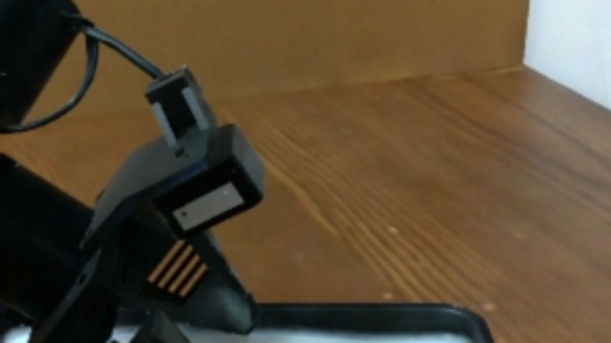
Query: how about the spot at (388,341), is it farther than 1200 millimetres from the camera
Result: No.
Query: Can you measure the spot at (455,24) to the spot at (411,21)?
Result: Looks like 50 millimetres.
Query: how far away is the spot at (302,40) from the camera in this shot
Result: I'd say 1084 millimetres.
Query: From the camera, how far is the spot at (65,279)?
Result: Close to 484 millimetres.
